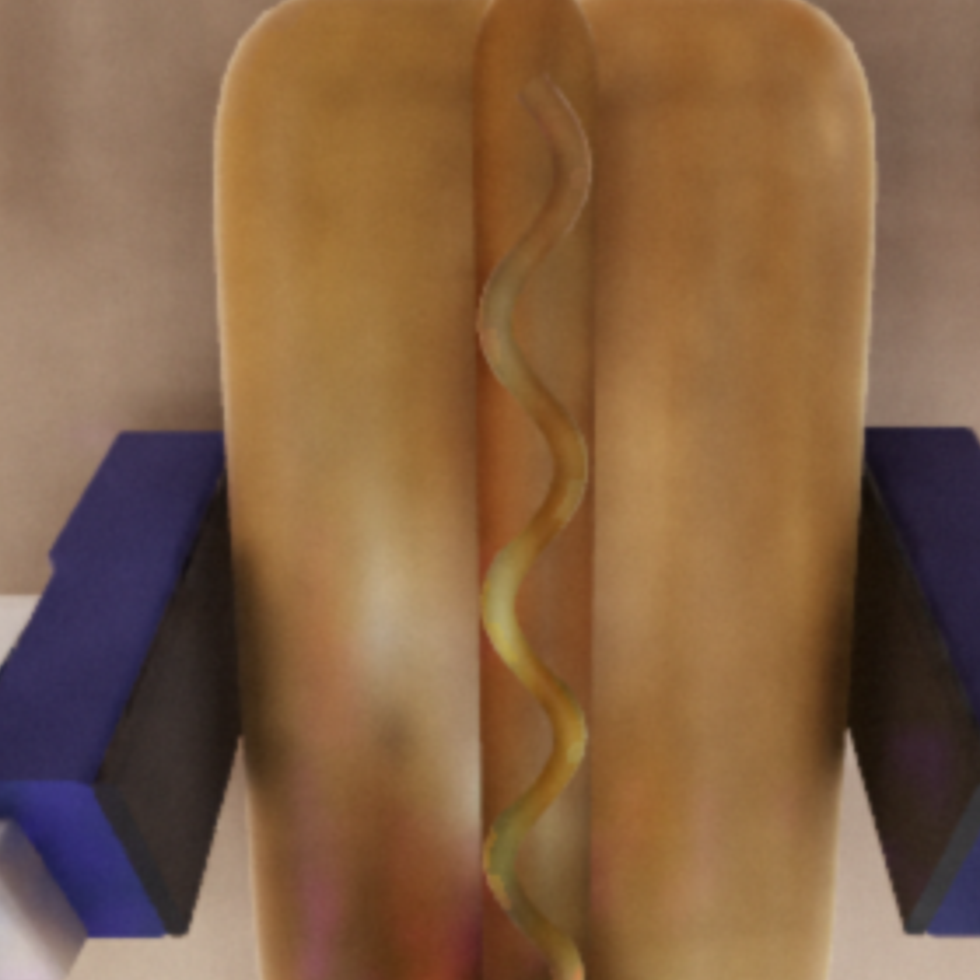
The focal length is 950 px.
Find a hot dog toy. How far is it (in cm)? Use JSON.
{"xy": [512, 442], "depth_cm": 6.5}
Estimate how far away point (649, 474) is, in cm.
6.7
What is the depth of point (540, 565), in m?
0.066
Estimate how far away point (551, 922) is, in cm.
7.1
